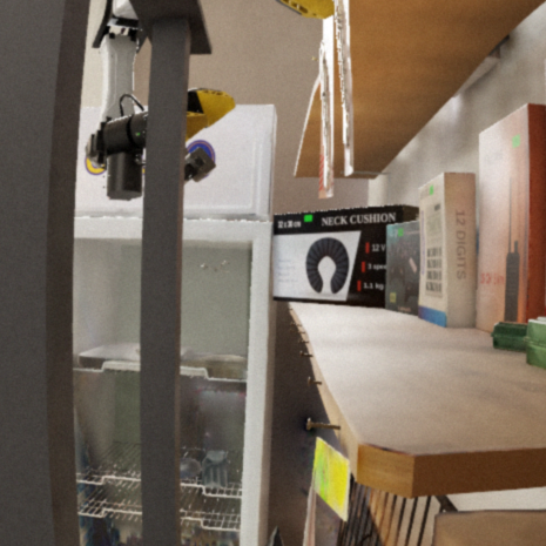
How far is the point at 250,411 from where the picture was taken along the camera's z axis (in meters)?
1.30

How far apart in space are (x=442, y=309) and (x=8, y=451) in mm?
596

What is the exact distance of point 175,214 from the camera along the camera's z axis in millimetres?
702

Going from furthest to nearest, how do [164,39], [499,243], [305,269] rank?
[305,269], [164,39], [499,243]

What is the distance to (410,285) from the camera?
965 millimetres

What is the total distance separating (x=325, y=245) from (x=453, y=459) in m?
1.00

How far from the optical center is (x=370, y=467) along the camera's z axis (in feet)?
0.78

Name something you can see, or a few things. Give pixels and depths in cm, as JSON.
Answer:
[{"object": "white calculator box", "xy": [453, 221], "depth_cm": 74.1}]

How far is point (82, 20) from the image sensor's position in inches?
12.46

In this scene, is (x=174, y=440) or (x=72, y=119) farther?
(x=174, y=440)

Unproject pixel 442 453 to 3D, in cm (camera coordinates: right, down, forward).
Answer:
(6.6, 6.9, 22.2)

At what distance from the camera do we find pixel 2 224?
283 mm

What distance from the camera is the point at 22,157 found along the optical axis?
0.929 ft

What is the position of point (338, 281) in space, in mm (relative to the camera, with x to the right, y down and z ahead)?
(128, 16, 1187)

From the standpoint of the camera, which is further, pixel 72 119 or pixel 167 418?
pixel 167 418

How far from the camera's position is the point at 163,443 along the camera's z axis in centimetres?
69.6

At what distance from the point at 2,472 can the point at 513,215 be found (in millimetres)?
546

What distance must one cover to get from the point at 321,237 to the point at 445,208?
1.621 feet
